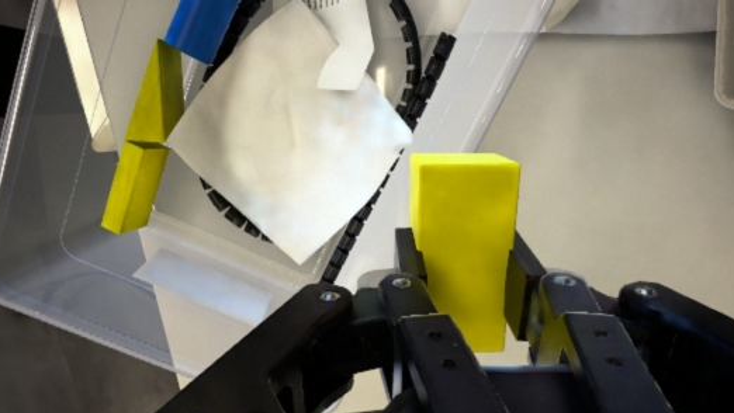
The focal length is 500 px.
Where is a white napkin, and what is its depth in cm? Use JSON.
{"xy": [317, 160], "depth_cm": 33.8}
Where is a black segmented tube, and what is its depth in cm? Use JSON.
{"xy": [415, 79], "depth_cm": 32.0}
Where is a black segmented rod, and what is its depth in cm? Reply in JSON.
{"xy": [440, 56], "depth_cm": 31.7}
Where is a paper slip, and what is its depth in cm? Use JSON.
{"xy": [350, 56], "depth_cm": 32.2}
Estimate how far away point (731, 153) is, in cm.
36.2
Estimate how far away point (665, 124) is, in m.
0.353
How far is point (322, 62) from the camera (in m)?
0.322
